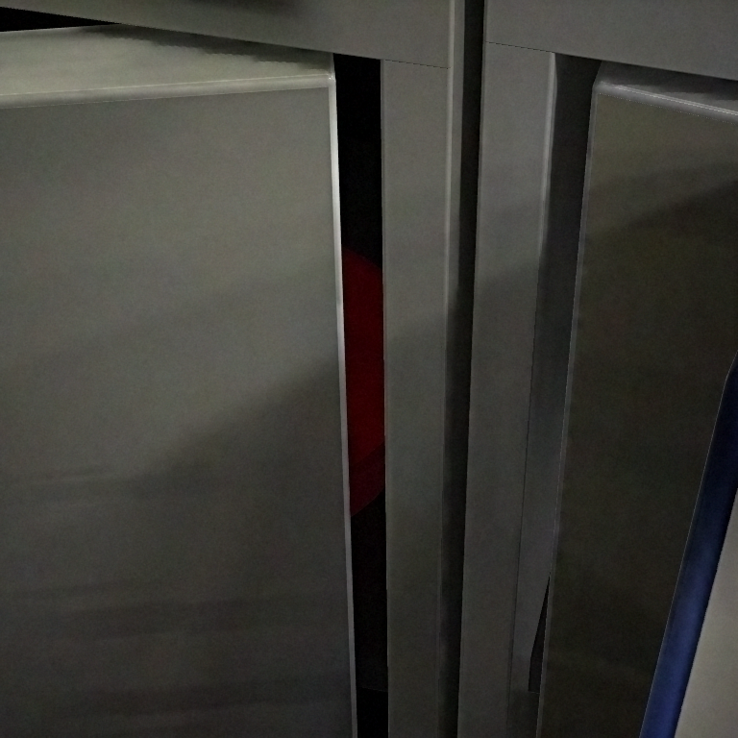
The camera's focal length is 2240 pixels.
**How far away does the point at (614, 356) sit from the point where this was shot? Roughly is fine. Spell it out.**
fifty-two centimetres

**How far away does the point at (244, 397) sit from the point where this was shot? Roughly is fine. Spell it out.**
fifty-four centimetres

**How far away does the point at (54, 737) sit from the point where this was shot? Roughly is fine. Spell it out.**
sixty-five centimetres

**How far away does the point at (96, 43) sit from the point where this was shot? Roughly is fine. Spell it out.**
forty-seven centimetres

